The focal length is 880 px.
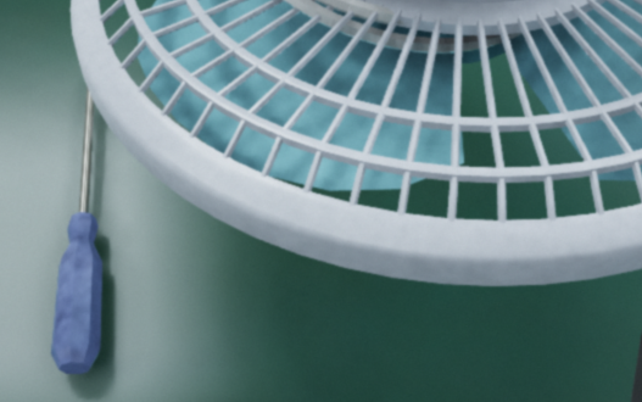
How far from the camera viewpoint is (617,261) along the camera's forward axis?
0.188 m

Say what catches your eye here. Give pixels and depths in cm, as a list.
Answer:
- white desk fan [372,112]: 19.9 cm
- purple handled screwdriver [82,255]: 30.0 cm

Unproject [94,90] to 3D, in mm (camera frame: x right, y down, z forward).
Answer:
(-57, -28, 223)

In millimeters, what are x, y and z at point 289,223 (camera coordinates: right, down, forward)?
(-7, 5, 191)

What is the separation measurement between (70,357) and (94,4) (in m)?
0.112

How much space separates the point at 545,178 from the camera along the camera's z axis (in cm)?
18.7

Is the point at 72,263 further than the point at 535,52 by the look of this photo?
Yes

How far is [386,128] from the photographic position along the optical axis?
0.719ft

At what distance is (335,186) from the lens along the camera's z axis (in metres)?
0.205

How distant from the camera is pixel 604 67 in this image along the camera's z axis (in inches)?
8.10

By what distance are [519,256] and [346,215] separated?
38mm

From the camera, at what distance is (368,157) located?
0.623 ft

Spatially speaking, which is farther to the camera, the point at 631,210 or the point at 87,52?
the point at 87,52

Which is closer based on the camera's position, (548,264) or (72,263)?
(548,264)

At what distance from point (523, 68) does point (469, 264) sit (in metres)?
0.079

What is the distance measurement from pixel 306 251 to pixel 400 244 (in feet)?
0.072

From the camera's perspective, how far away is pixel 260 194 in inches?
7.65

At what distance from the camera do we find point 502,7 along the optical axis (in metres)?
0.216
